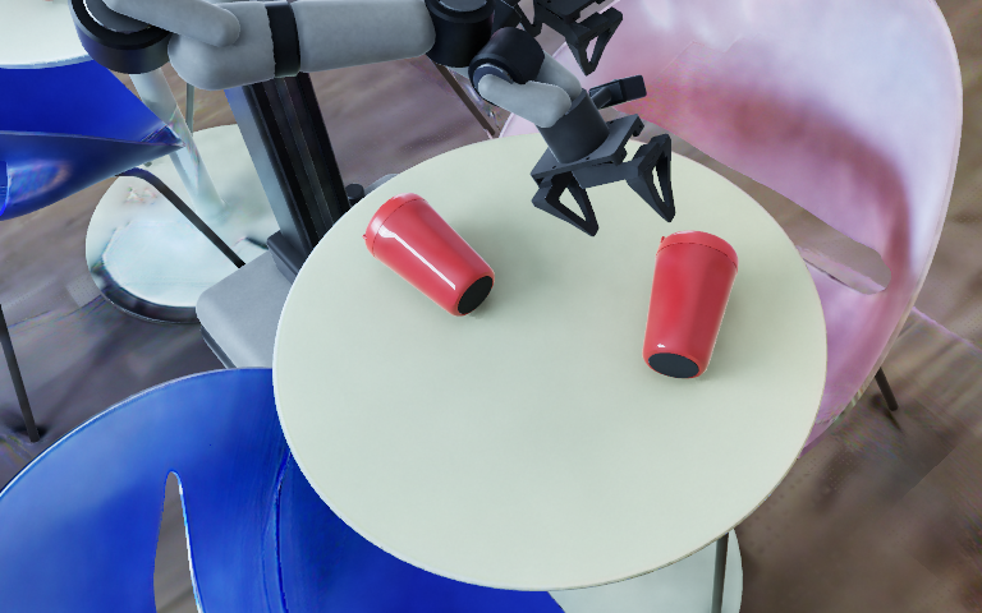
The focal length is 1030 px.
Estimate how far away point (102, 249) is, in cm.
217.0
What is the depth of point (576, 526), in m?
0.987
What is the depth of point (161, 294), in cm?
208.0
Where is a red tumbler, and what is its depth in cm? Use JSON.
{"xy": [698, 291], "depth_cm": 104.1}
